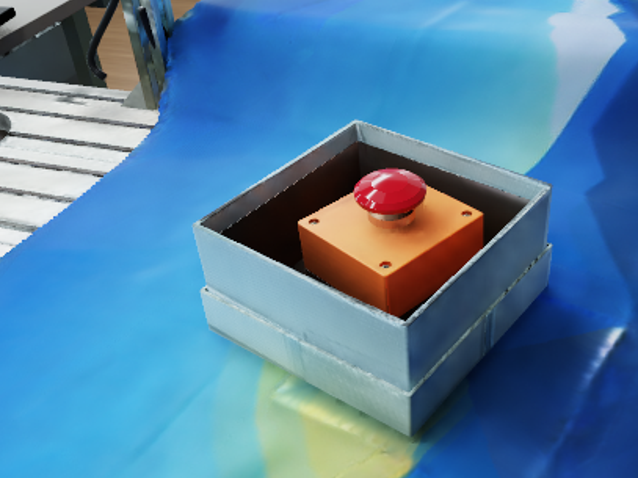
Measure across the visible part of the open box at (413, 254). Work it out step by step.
Real size ≈ 15.7 cm
Edge pixels: (261, 179), (498, 297)
Size in the image = sqrt((498 - 261)^2 + (297 - 179)^2) = 265 px
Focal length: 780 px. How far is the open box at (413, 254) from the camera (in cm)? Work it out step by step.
Depth = focal length * real size / size in the image = 780 * 15.7 / 265 = 46.2 cm
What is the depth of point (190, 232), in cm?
55.7
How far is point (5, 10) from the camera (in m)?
0.909
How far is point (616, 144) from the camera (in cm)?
59.6
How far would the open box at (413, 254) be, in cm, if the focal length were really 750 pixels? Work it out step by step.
Depth = focal length * real size / size in the image = 750 * 15.7 / 265 = 44.4 cm
